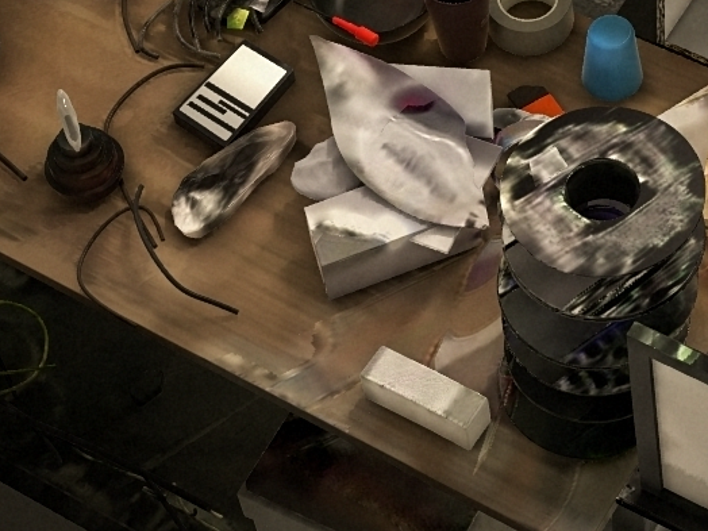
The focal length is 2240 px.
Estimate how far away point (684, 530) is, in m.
2.183
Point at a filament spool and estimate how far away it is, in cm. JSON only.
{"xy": [545, 227], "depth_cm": 213.3}
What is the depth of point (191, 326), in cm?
256.6
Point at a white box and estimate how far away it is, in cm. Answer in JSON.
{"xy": [372, 238], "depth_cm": 253.7}
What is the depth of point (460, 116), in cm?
263.5
